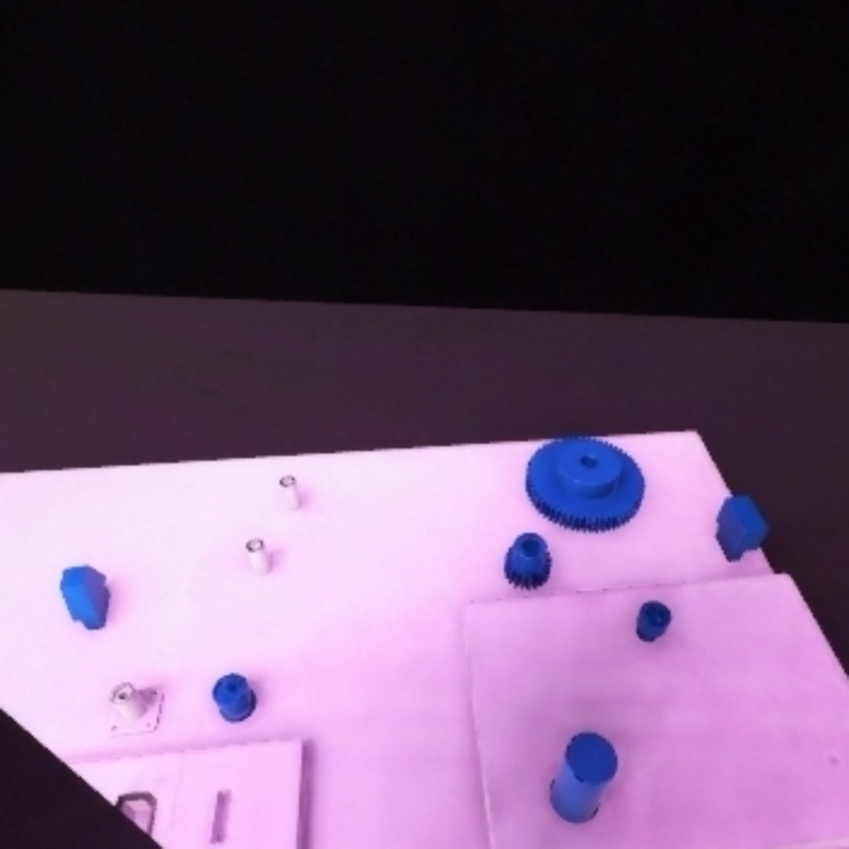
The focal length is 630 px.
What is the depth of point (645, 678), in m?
0.249
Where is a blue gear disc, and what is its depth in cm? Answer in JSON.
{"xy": [558, 493], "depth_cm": 32.1}
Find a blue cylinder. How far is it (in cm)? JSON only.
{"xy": [582, 768], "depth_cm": 18.9}
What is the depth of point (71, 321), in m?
0.439
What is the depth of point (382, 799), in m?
0.227
